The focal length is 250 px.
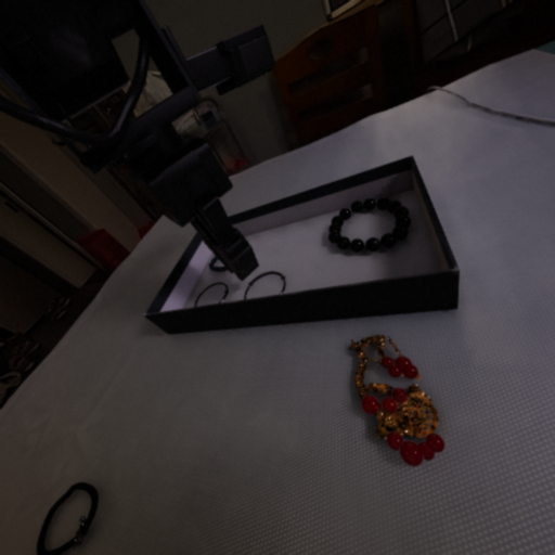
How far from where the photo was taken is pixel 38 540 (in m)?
0.200

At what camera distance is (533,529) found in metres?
0.109

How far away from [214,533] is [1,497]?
26.9cm

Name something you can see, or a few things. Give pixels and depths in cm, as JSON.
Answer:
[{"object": "gold red jewellery", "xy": [399, 424], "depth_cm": 14.8}, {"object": "black hair tie", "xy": [86, 525], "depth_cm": 18.5}, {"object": "black large bead bracelet", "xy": [335, 229], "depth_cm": 29.2}]

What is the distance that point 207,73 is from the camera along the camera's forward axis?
0.615ft

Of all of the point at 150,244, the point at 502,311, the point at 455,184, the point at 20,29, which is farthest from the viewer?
the point at 150,244

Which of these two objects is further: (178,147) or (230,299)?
(230,299)

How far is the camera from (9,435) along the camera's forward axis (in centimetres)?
32.1

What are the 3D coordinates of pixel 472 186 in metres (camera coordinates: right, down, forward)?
(0.206, -0.096, 0.263)

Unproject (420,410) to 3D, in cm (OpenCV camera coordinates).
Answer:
(8.8, 8.2, 15.4)

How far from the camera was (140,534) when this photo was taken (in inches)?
6.90

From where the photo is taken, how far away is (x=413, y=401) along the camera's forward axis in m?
0.153

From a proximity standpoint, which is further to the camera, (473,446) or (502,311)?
(502,311)

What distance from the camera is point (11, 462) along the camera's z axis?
284mm

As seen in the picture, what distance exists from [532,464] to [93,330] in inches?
20.62

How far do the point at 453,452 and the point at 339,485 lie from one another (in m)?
0.066

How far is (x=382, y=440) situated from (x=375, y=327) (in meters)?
0.079

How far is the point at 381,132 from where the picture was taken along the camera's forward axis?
0.452 meters
